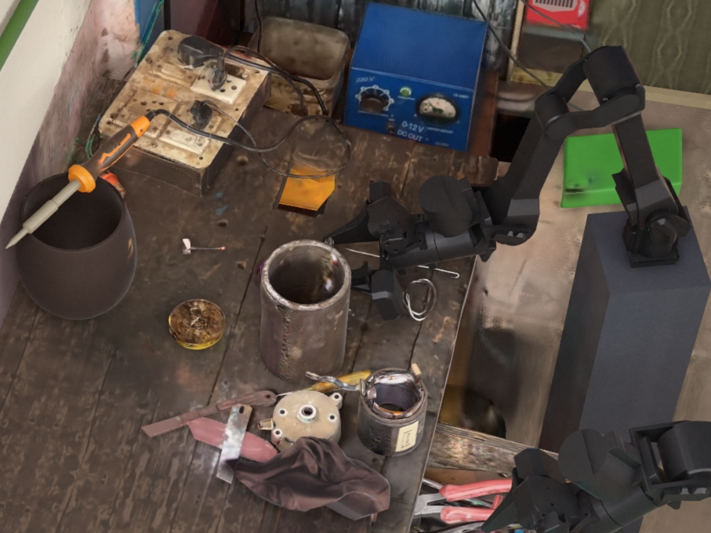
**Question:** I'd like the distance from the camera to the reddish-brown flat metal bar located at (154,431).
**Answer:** 2.73 m.

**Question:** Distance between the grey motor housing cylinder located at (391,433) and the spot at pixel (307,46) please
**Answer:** 0.96 m.

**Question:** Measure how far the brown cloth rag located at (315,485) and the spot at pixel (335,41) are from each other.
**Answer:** 1.03 m.

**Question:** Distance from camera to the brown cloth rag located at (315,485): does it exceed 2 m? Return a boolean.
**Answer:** True

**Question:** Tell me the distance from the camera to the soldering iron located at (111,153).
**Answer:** 2.78 m.

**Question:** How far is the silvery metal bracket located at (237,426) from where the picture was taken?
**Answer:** 2.73 m.

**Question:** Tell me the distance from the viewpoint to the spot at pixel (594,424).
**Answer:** 3.16 m.

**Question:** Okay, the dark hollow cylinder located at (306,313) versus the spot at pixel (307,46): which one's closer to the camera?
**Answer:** The dark hollow cylinder located at (306,313).

